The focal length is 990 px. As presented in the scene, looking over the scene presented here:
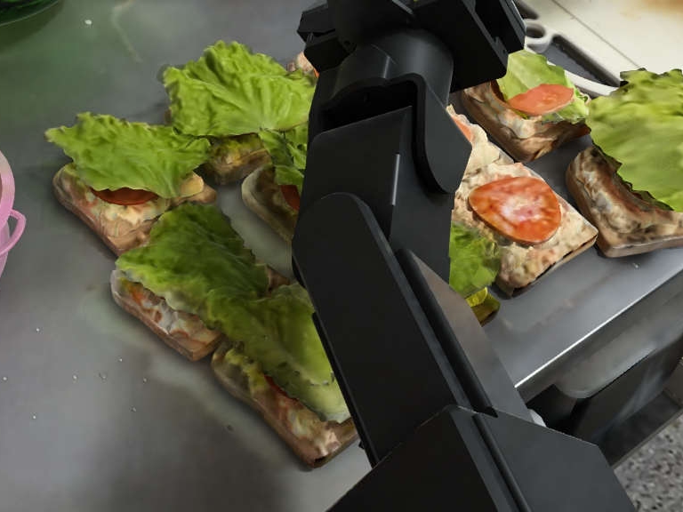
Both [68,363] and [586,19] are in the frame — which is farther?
[586,19]

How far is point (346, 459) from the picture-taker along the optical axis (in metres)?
0.593

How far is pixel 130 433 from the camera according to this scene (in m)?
0.593

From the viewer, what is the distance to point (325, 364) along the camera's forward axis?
1.942ft

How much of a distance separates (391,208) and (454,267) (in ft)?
0.631

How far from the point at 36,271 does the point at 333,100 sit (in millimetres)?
265

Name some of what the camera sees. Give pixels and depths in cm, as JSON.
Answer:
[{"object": "tomato slice", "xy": [495, 203], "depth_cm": 70.6}, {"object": "frilly lettuce leaf", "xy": [637, 114], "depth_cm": 72.2}, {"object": "pale green lettuce", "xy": [530, 74], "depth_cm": 79.7}]

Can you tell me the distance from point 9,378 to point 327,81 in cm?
27.3

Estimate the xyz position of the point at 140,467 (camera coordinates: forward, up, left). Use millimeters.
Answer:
(578, -125, 118)

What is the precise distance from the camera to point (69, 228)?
2.286 ft

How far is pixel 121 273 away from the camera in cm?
65.1

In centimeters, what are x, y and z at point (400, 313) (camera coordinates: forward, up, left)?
(41.6, -2.4, -2.5)

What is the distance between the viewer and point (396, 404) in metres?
0.396

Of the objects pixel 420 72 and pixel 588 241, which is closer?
pixel 420 72

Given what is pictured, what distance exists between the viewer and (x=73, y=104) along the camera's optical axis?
783mm

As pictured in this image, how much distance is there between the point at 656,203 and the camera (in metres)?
0.698

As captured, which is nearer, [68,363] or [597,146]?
[68,363]

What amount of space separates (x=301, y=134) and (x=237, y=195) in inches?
2.59
